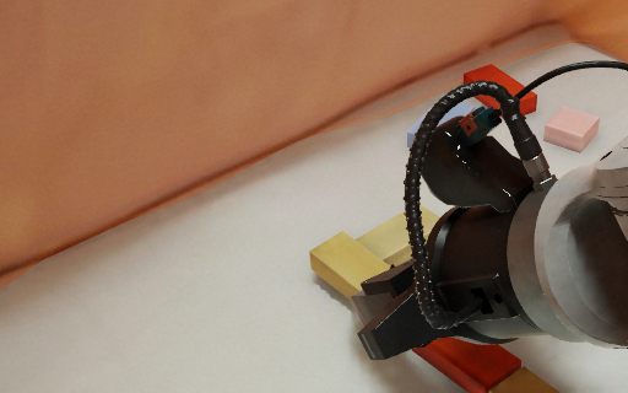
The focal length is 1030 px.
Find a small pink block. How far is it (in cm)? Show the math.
Position in the image: (582, 130)
Endpoints: (548, 121), (594, 136)
Apparent size = √((594 - 548)² + (136 - 121)²) = 48 px
True size ≈ 3.6 cm
Depth = focal length × true size / apparent size = 1030 × 3.6 / 48 = 77.2 cm
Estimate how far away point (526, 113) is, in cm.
78.7
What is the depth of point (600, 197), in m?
0.396
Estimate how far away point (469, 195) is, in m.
0.488
